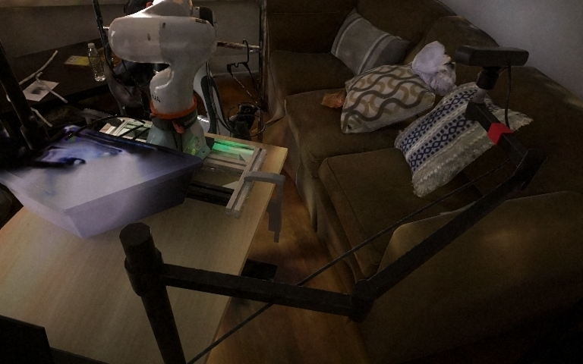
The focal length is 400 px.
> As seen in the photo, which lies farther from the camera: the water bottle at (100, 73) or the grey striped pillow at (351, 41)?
The grey striped pillow
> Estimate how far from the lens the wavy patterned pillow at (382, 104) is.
1.85 meters
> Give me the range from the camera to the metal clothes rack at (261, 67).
1.70 meters
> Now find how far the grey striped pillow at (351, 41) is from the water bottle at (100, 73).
1.45 meters
